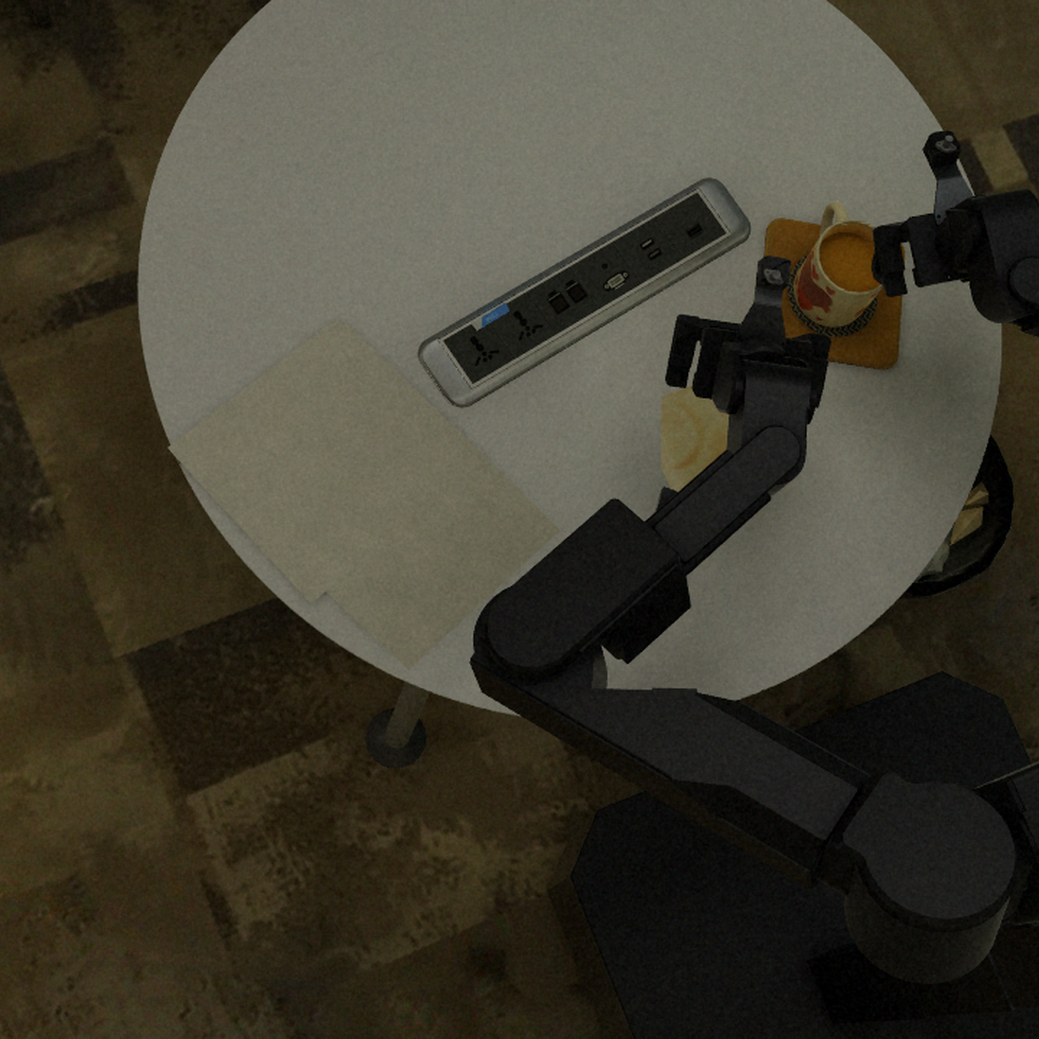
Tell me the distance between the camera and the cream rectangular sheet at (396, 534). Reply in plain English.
1.89 m.
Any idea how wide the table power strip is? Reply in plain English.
0.08 m, roughly.
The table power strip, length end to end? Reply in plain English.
It's about 0.38 m long.
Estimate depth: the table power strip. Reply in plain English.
Approximately 1.95 m.
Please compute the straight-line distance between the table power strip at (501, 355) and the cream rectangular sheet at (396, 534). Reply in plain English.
roughly 0.22 m
